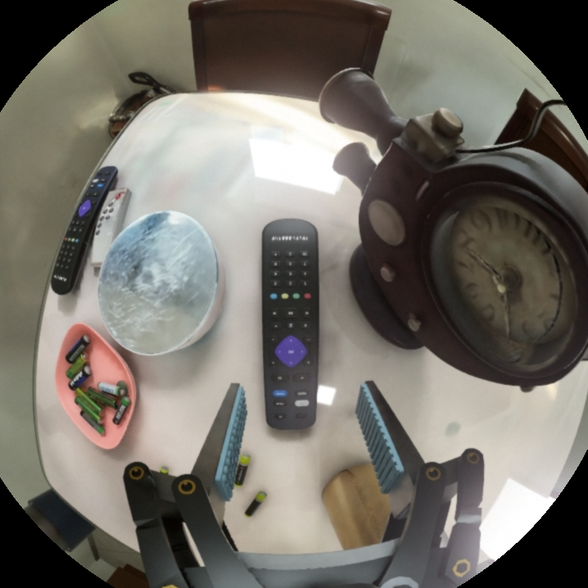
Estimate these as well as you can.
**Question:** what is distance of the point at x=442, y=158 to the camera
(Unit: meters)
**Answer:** 0.084

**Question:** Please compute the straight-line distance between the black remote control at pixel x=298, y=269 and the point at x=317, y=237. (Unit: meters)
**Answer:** 0.036

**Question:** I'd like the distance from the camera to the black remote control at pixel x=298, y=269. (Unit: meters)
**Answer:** 0.206

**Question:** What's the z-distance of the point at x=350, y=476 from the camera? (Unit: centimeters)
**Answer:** 18.4

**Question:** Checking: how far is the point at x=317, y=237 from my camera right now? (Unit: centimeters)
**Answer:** 21.3

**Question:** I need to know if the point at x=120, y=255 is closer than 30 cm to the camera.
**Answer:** Yes.

